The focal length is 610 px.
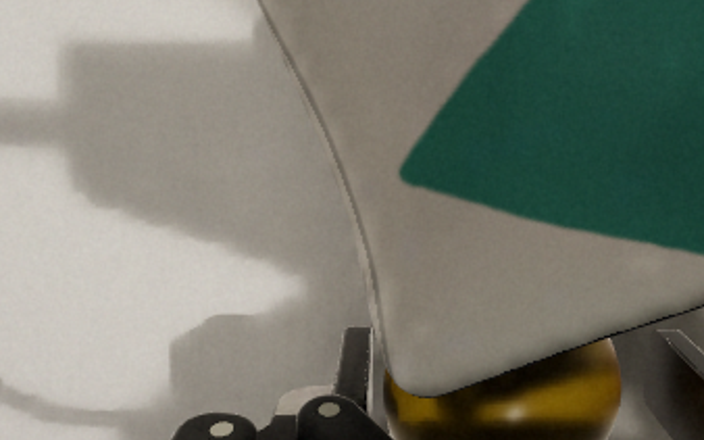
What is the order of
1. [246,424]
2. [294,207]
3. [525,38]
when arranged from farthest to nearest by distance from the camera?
[294,207] > [246,424] > [525,38]

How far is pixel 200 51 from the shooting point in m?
0.166

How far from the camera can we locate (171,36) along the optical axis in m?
0.166

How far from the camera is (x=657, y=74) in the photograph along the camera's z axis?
0.083m

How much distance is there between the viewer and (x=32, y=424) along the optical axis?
0.645 ft

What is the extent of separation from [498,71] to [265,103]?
95mm

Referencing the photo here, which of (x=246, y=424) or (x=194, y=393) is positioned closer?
(x=246, y=424)

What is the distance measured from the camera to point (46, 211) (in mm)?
179

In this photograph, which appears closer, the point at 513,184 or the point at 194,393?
the point at 513,184

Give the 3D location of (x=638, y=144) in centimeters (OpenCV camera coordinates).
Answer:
(4.2, -1.1, 8.7)

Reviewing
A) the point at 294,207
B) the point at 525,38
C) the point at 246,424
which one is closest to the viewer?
the point at 525,38

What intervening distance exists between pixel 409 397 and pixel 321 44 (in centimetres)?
8.7

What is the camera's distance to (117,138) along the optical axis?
6.82 inches

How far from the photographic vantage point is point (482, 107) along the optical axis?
0.286 feet

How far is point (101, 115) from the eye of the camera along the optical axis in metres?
0.172

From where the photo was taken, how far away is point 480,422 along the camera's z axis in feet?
0.424

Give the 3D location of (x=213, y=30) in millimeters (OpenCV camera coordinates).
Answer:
(-36, -50, 165)

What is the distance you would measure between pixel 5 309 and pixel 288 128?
99 millimetres

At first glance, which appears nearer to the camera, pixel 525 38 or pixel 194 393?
pixel 525 38

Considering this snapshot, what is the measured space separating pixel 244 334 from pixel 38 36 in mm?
98

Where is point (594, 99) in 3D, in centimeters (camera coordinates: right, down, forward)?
(3.5, -1.7, 8.6)

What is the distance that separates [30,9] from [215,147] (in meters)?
0.057

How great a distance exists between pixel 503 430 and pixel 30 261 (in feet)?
0.457
